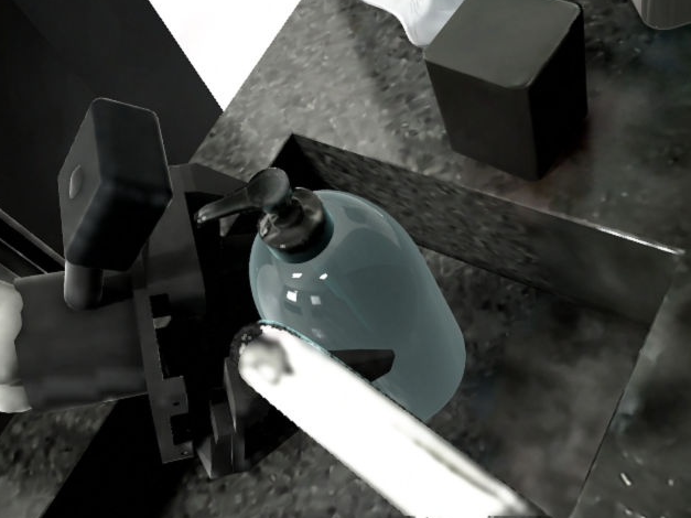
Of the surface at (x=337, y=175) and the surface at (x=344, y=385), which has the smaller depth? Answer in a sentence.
For the surface at (x=337, y=175) versus the surface at (x=344, y=385), closer to the camera is the surface at (x=344, y=385).
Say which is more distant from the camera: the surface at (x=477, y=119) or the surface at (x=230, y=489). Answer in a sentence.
Checking the surface at (x=477, y=119) against the surface at (x=230, y=489), the farther from the camera turns out to be the surface at (x=230, y=489).
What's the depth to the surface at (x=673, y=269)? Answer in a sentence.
The surface at (x=673, y=269) sits 42.1 cm from the camera.
